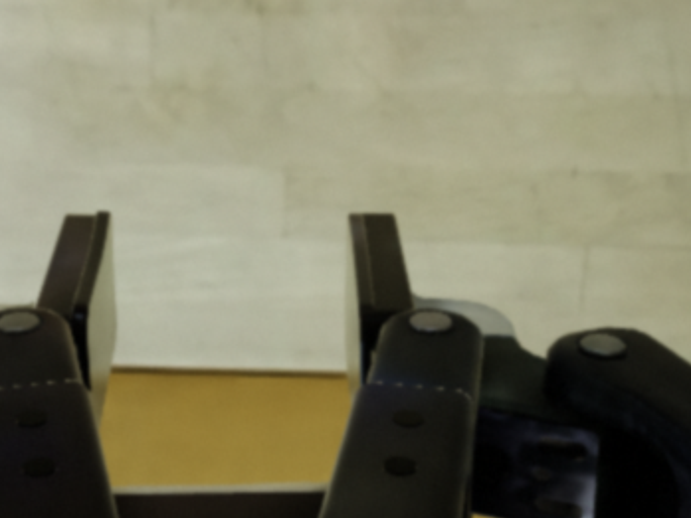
Point [119, 410] has a depth from the camera of 681 millimetres.
Of the pair point [76, 250] and point [331, 443], the one farther out is point [331, 443].
The camera sees point [226, 463] at a depth of 639 millimetres.
